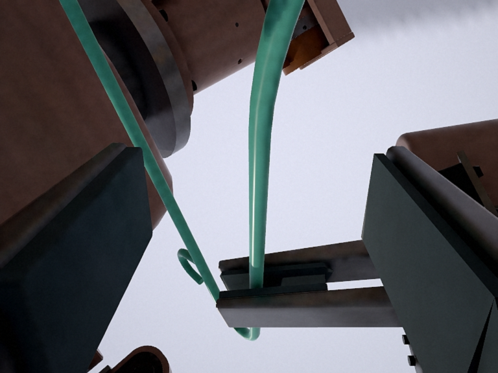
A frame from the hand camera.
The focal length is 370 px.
the spot at pixel (139, 361) L/R of the jaws: left
lateral correction for the spot at pixel (177, 223): left
range to the spot at pixel (23, 130) from gripper tips (millimetres): 167
forward end effector travel left to the spot at pixel (139, 361) (millimetres): 154
fingers-to-spot at pixel (139, 361) vertical offset, tool frame (millimetres): down by 239
the spot at pixel (177, 223) up/down offset (gripper frame) (millimetres): down by 55
